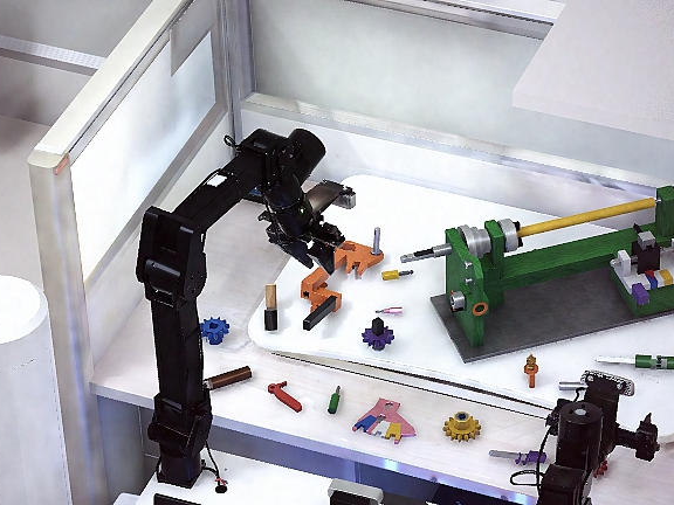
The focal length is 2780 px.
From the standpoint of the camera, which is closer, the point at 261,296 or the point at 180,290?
the point at 180,290

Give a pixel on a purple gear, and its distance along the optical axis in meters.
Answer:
(384, 337), 4.293 meters

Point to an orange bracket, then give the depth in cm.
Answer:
(324, 304), 435.1 cm

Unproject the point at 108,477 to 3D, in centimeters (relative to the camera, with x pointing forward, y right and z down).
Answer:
(454.2, -37.4, 36.8)

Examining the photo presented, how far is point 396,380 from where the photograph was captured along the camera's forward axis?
4.329 metres

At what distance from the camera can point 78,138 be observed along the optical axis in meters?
4.147

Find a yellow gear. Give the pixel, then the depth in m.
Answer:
[465,426], 4.226 m

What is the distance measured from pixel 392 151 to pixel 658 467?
30.66 inches

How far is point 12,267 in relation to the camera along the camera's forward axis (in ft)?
15.070

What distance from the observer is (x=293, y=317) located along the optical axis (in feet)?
14.383

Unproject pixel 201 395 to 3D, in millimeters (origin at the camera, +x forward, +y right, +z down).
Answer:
(4092, -199, 211)

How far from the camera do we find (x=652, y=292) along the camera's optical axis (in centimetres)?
431.7

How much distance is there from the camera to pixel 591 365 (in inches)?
168.10

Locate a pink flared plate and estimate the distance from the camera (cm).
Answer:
(399, 430), 424.5 cm

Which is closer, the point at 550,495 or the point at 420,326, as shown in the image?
the point at 550,495

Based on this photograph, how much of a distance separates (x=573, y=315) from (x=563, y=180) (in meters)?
0.284

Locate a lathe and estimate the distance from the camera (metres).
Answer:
(499, 297), 4.362 metres

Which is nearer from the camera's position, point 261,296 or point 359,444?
point 359,444

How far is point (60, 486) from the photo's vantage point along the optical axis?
4.127 meters

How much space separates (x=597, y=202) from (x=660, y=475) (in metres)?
0.561

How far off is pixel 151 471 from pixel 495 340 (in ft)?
2.350

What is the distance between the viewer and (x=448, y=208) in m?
4.587
